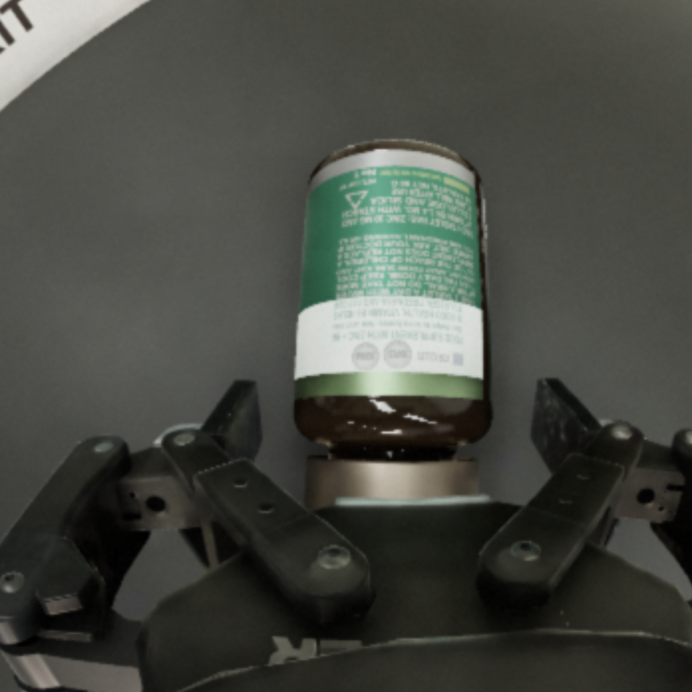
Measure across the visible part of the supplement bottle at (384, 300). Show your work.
Real span: about 5.7 cm
Edges: (300, 300), (488, 300)
Apparent span = 488 - 300 = 188 px
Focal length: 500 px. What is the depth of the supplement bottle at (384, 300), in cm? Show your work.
Distance = focal length * real span / apparent span = 500 * 5.7 / 188 = 15.2 cm
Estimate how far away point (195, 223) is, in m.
0.209
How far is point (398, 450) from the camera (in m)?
0.136
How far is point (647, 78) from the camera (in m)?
0.238
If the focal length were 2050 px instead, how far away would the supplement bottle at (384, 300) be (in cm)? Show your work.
Distance = focal length * real span / apparent span = 2050 * 5.7 / 188 = 62.2 cm
